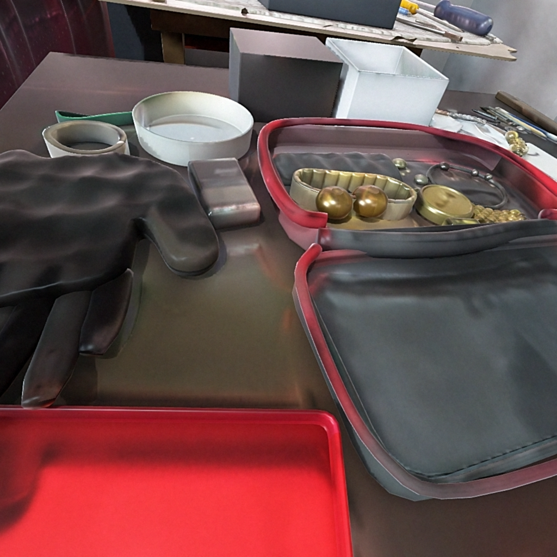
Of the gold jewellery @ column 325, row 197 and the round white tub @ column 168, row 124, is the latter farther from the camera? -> Yes.
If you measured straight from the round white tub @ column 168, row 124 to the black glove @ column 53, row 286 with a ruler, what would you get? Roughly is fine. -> 20 cm.
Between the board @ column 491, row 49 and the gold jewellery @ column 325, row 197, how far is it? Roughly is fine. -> 44 cm.
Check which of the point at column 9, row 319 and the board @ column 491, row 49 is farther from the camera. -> The board @ column 491, row 49.
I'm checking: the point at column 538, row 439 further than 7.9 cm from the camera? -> Yes.
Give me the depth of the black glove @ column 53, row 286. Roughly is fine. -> 15 cm.
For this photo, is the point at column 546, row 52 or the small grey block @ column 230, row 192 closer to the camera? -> The small grey block @ column 230, row 192.
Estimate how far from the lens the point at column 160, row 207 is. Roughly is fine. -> 19 cm.
